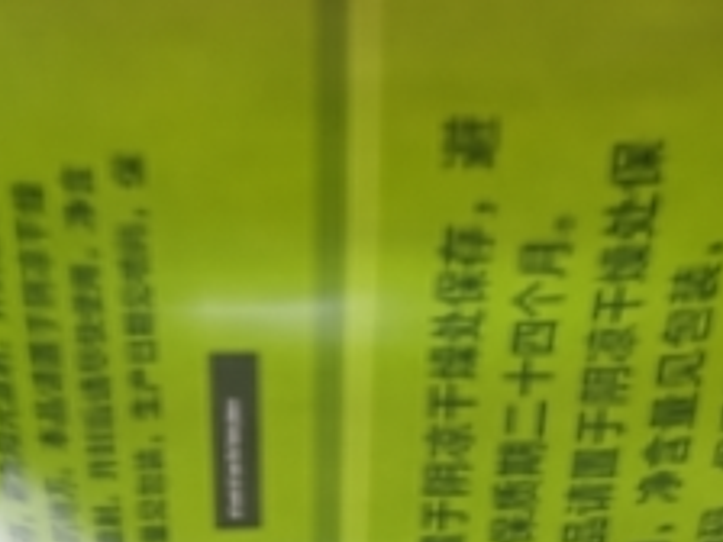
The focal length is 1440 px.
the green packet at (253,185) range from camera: 3.0 inches
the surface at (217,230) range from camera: 3.1 inches
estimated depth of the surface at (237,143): 3.0 inches
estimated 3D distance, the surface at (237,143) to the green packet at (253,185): 0.1 inches
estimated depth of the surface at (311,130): 3.0 inches
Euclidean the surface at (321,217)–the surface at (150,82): 0.5 inches
